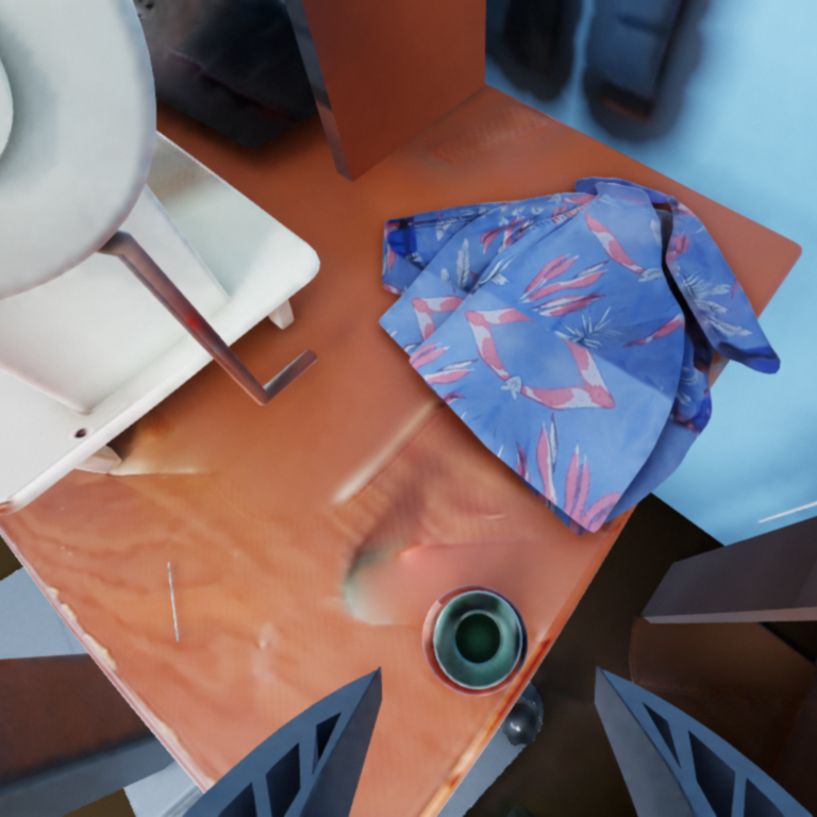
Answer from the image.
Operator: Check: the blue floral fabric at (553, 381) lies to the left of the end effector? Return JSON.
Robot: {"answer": false}
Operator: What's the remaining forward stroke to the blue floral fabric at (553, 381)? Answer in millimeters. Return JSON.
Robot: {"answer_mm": 149}
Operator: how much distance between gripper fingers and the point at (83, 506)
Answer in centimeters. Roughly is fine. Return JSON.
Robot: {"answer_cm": 24}
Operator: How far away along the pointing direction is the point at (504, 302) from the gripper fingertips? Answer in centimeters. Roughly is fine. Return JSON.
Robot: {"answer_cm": 18}
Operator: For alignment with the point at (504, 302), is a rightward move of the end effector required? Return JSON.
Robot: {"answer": true}
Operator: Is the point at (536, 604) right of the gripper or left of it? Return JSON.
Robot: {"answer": "right"}
